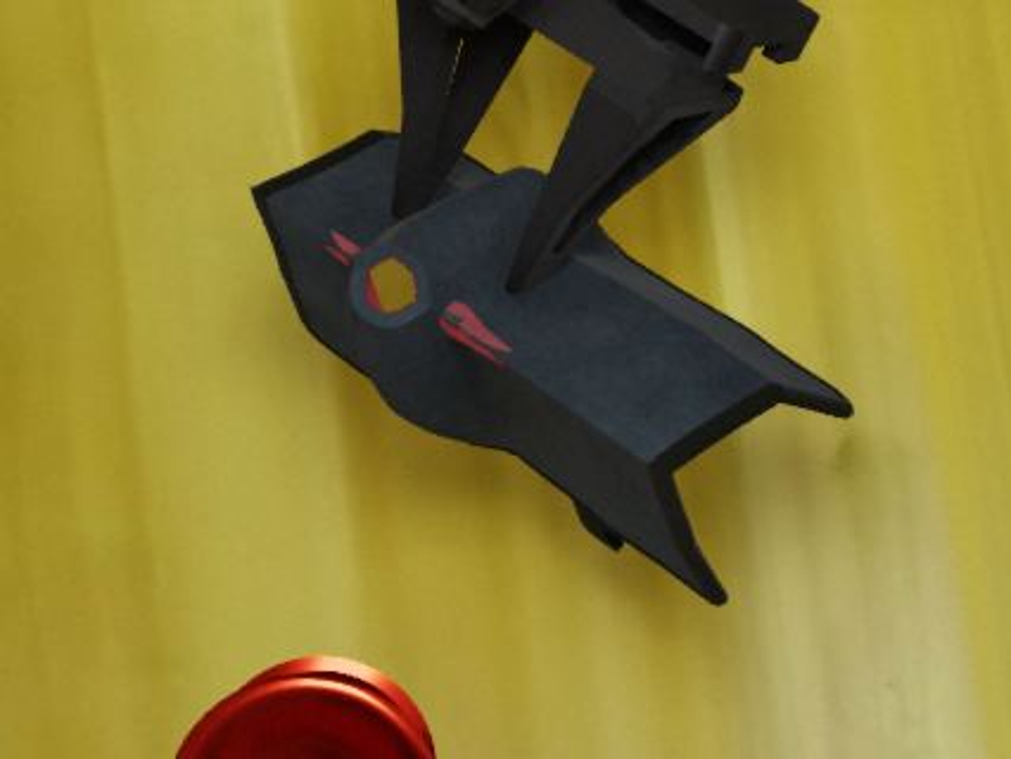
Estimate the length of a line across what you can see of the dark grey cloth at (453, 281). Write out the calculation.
Real size ≈ 13.9 cm
Endpoints: (288, 170), (703, 450)
Apparent size = √((703 − 288)² + (450 − 170)²) = 501 px
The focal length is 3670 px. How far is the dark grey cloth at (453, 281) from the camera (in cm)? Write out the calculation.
Depth = focal length × real size / apparent size = 3670 × 13.9 / 501 = 101.8 cm
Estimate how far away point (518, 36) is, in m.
1.008
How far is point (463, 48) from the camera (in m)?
1.009
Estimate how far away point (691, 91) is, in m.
0.956
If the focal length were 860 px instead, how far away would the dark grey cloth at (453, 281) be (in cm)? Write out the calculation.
Depth = focal length × real size / apparent size = 860 × 13.9 / 501 = 23.9 cm
